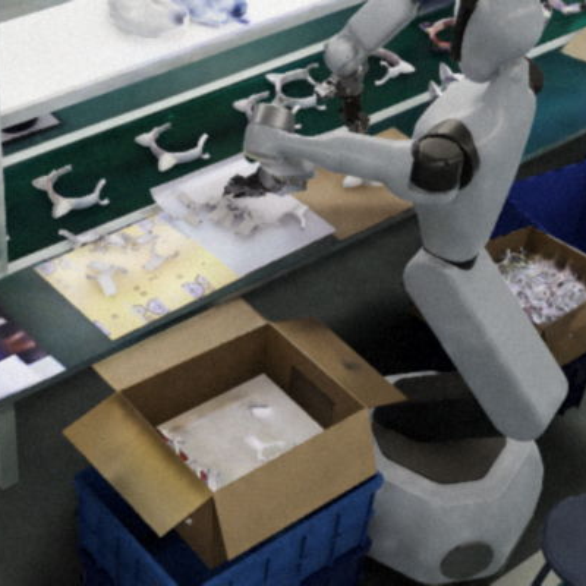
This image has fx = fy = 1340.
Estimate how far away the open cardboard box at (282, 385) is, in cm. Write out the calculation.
Physical span ≈ 48.6 cm
Edge pixels: (165, 442), (354, 350)
Apparent span = √((354 - 165)² + (442 - 350)²) = 210 px
Distance from the camera = focal length · physical span / apparent span = 1340 · 48.6 / 210 = 310.1 cm
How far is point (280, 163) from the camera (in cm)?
287.9
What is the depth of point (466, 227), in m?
2.87
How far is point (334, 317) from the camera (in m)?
4.16
